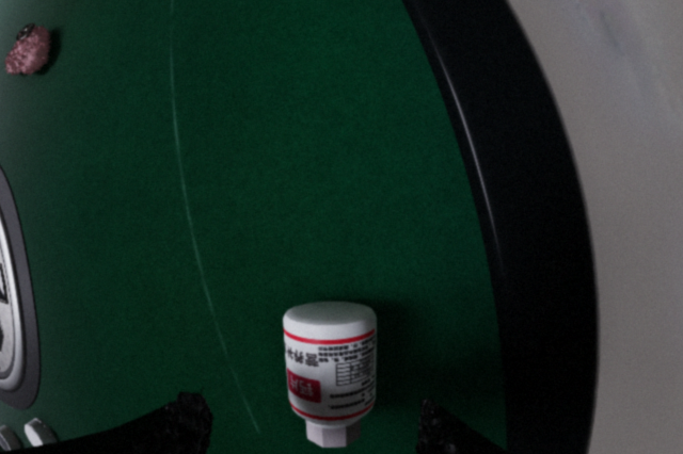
Q1. State the distance between the gripper fingertips and the small white medicine bottle seen at (340,353). [cm] Leave out the unit.
A1. 2.6

Q2. Robot self-check: advance 3 cm in gripper direction; still short of point (469,164)?
A2. Yep

Q3. How far should the end effector advance along its axis to be level with point (358,435) in cm? Leave out the unit.
A3. 2.4

Q4. Is it an upward or downward move in the gripper's image to point at point (488,145)?
A4. up

Q5. Does the end effector have to travel left to line up with point (469,164)?
A5. Nope

Q6. What side-to-side motion aligns the claw with point (358,435) in cm? Leave out the unit. Positive means right.
A6. +1.7

Q7. How far off is point (488,145) from whoever took this picture in cm? Leave out the unit.
A7. 12.8

